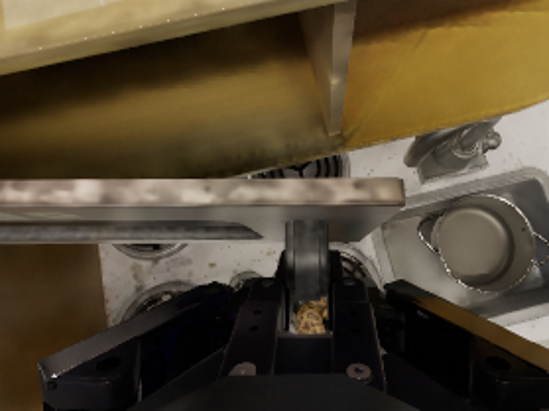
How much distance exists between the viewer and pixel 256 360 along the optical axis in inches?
3.78

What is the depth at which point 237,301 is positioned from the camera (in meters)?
0.146

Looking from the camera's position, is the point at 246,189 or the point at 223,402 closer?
the point at 223,402

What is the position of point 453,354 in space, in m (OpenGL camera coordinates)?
(0.054, -0.044, -0.117)

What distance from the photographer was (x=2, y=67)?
13.0cm

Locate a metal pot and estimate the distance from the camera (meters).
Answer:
(496, 240), 0.554 meters

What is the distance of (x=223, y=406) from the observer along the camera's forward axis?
0.179ft

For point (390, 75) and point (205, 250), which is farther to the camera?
point (205, 250)

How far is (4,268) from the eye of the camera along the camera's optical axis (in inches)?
15.51

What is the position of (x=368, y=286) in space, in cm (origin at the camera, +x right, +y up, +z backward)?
(3.7, -3.1, -15.3)

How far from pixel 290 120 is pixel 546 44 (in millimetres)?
209

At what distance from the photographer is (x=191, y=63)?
31.4cm

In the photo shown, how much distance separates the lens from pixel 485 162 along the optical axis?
495 millimetres

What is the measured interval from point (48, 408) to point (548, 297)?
1.848ft

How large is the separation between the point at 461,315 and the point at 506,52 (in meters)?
0.258

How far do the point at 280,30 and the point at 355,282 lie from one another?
0.778 feet

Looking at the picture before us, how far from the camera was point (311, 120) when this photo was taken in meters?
0.295

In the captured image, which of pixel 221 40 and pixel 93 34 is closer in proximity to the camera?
pixel 93 34
